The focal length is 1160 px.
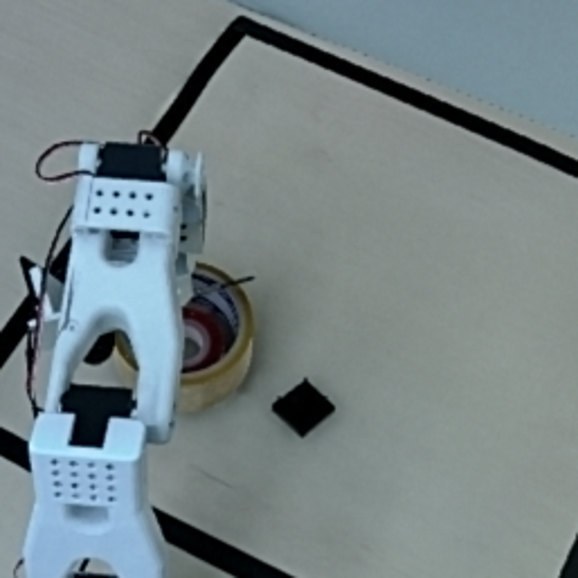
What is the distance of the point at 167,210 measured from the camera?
0.576 m

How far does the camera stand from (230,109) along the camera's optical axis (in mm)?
912

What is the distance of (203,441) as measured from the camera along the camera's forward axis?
2.531 feet

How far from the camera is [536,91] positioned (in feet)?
3.103

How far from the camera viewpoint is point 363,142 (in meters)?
0.904

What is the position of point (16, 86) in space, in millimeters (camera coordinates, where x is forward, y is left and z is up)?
(909, 213, 157)

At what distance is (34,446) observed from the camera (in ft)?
1.658

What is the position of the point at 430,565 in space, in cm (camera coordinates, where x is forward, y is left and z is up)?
(74.0, -9.1, -17.9)

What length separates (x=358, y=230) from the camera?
0.864 metres

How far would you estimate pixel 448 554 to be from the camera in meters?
0.744

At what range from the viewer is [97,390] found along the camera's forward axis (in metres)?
0.540
